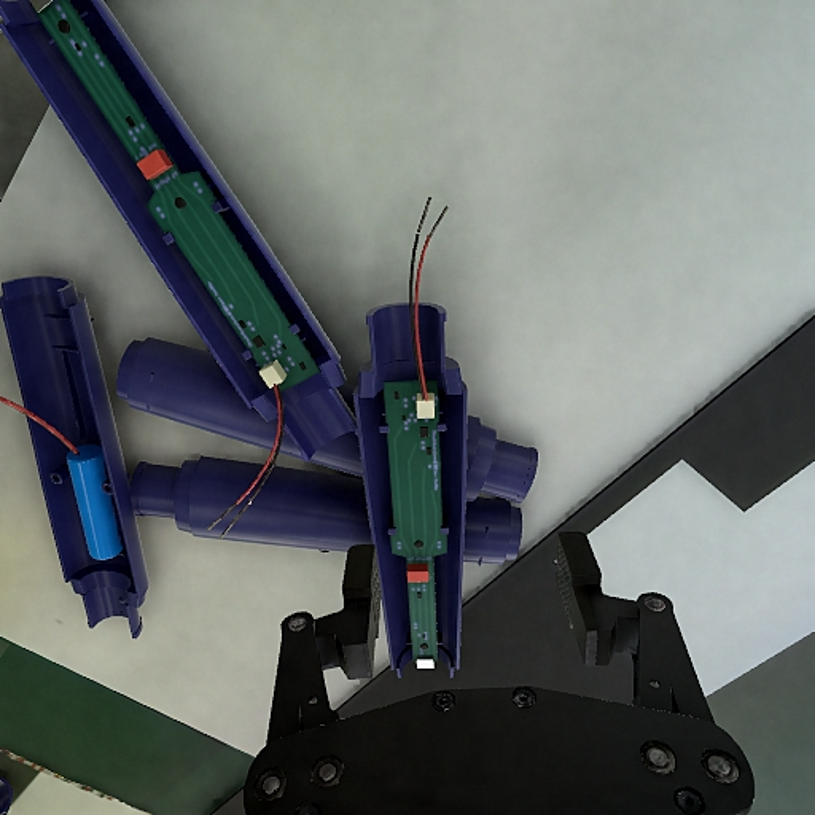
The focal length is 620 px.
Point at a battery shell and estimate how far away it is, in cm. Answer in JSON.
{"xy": [89, 500], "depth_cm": 25.6}
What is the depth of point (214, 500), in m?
0.26
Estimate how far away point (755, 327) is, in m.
0.23
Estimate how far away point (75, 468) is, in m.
0.25
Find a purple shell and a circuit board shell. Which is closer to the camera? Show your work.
Purple shell: pixel (212, 234), depth ~ 20.4 cm
Circuit board shell: pixel (421, 516), depth ~ 24.0 cm
Compare the depths: 20.4 < 24.0
Closer to the camera: purple shell
